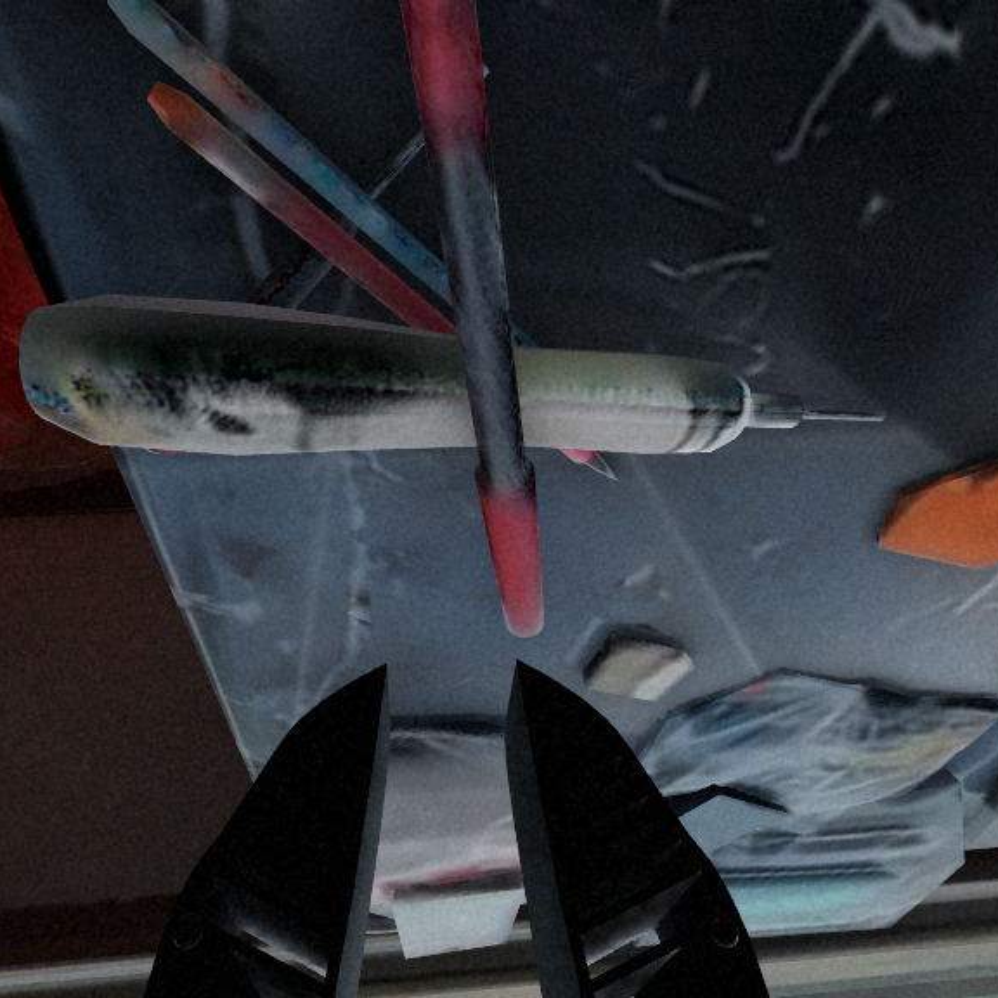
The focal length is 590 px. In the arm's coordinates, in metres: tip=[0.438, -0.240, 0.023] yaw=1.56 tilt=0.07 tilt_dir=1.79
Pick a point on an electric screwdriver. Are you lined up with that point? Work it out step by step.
Electric screwdriver: pixel (371, 383)
Spot straight below the gripper: (425, 447)
Gap right in the image ~ -0.013 m
Gap up in the image ~ 0.044 m
Image right, in the arm's axes = (cos(yaw), sin(yaw)) = (cos(1.56), sin(1.56)) = (0.011, 1.000)
Image up, in the arm's axes = (-sin(yaw), cos(yaw)) = (-1.000, 0.011)
Move = gap right * image right + gap up * image up = -0.013 * (0.011, 1.000) + 0.044 * (-1.000, 0.011) = (-0.044, -0.013) m
Target = tip + move = (0.438, -0.240) + (-0.044, -0.013) = (0.394, -0.253) m
Distance to move = sqrt((-0.044)**2 + (-0.013)**2) = 0.046 m
Lined up (within 0.02 m)? 0.046 >= 0.02, so no
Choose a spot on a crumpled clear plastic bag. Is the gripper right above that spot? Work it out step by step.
Crumpled clear plastic bag: pixel (785, 756)
Spot straight below the gripper: (425, 447)
Gap right in the image ~ 0.182 m
Gap up in the image ~ -0.188 m
Image right, in the arm's axes = (cos(yaw), sin(yaw)) = (cos(1.56), sin(1.56)) = (0.011, 1.000)
Image up, in the arm's axes = (-sin(yaw), cos(yaw)) = (-1.000, 0.011)
Move = gap right * image right + gap up * image up = 0.182 * (0.011, 1.000) + (-0.188) * (-1.000, 0.011) = (0.190, 0.180) m
Target = tip + move = (0.438, -0.240) + (0.190, 0.180) = (0.628, -0.060) m
Distance to move = sqrt(0.190**2 + 0.180**2) = 0.262 m
Lined up (within 0.02 m)? 0.262 >= 0.02, so no
